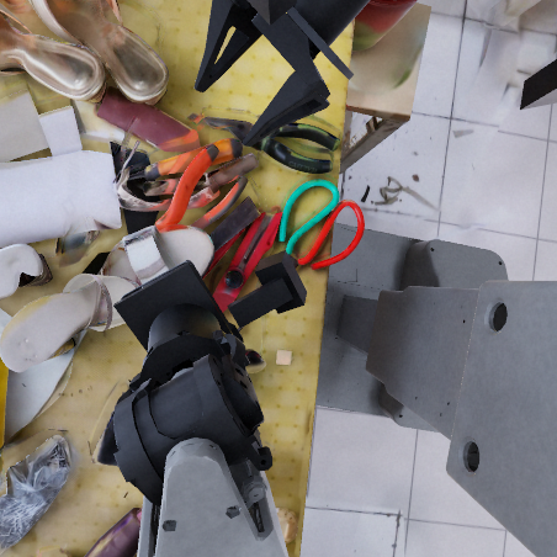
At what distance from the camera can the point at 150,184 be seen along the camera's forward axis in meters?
0.57

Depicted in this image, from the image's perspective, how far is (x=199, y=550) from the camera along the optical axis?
0.21 metres

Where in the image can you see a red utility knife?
[240,272]

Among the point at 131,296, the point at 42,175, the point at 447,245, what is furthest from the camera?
the point at 447,245

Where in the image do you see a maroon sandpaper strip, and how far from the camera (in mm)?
(120, 116), 578 mm

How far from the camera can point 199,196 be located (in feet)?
1.86

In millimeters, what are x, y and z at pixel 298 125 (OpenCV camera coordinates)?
(27, -201, 593)

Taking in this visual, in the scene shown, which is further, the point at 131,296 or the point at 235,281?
the point at 235,281

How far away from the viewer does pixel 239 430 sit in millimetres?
220

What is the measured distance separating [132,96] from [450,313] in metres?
0.47

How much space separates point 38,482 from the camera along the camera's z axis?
53.8 centimetres

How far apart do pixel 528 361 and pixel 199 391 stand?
0.803ft

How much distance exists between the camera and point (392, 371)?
735 millimetres

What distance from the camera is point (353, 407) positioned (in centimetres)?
122.7

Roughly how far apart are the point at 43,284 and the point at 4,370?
0.11m

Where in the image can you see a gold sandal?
(60,5)

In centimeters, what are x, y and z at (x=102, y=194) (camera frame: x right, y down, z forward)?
(-21.6, -10.3, 55.0)

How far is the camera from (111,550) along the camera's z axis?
0.54 meters

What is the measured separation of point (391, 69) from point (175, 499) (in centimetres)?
91.2

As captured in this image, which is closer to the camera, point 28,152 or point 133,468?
point 133,468

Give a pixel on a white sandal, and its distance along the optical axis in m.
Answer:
[48,340], 0.512 m
